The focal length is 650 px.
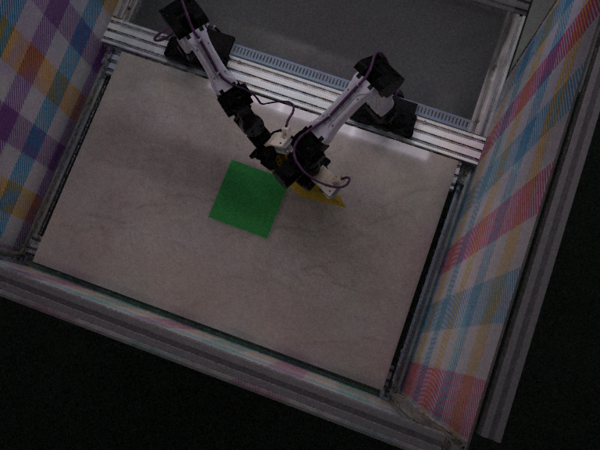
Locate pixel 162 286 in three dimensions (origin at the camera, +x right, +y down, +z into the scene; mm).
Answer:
(-406, 182, 1934)

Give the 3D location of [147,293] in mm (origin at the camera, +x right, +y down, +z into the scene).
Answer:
(-452, 202, 1933)

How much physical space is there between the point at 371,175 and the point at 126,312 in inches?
32.41

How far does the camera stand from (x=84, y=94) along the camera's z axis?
2.104 metres

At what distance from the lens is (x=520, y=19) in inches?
80.43

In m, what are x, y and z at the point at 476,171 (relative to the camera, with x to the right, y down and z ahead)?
(0.520, -0.158, 1.926)

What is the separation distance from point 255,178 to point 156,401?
1.151 meters

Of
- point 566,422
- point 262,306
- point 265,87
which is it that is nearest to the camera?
point 262,306

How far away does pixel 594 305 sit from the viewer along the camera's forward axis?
8.542 ft

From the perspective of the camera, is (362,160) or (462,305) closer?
(462,305)

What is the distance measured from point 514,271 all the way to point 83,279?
1.363 metres

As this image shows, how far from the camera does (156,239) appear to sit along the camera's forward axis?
1.961 meters

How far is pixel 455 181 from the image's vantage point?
1969mm

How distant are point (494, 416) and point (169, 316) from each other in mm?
1226

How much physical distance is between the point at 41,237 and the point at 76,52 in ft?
1.883

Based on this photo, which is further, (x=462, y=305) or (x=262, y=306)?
(x=262, y=306)

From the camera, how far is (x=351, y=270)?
1.915 metres

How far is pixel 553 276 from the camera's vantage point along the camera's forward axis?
2.633 m

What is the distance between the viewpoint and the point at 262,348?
6.382 ft

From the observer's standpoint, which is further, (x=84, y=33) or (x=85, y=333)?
(x=85, y=333)

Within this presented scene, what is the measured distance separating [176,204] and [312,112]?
506mm

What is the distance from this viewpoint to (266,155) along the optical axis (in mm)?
1794

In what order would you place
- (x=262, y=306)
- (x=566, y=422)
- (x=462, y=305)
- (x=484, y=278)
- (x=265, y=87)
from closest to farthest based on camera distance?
(x=484, y=278)
(x=462, y=305)
(x=262, y=306)
(x=265, y=87)
(x=566, y=422)
